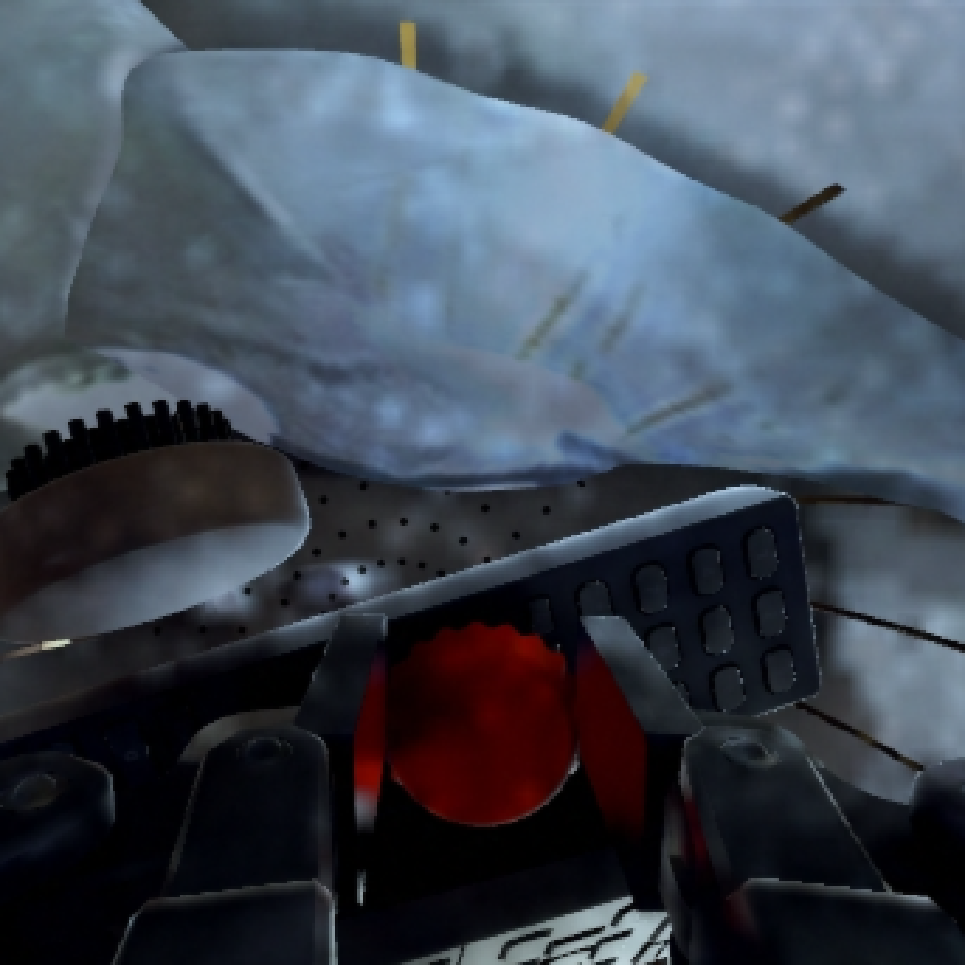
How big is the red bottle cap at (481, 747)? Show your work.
Real span: about 3.2 cm
Edges: (481, 624), (481, 826)
Span in the image = 826 - 624 = 202 px
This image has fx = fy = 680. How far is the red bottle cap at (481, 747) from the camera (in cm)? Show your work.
Distance = focal length * real span / span in the image = 680 * 3.2 / 202 = 10.8 cm
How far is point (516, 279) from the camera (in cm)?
10.5
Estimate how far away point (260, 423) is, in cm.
13.8
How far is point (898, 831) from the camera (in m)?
0.06
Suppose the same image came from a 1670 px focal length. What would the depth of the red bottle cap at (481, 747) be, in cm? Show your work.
Distance = focal length * real span / span in the image = 1670 * 3.2 / 202 = 26.5 cm
